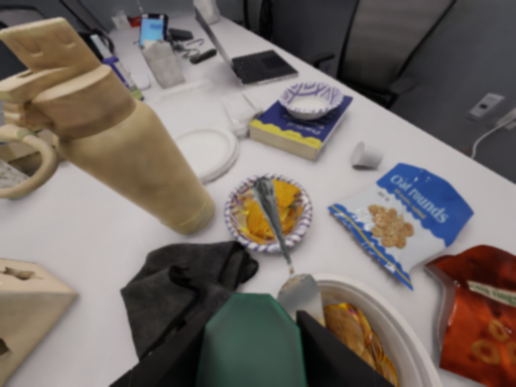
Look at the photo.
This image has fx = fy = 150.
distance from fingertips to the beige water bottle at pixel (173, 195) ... 17.4 centimetres
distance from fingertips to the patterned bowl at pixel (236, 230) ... 17.5 centimetres
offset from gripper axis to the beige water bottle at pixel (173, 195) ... left by 10.5 centimetres and up by 6.7 centimetres
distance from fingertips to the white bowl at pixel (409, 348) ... 18.6 centimetres
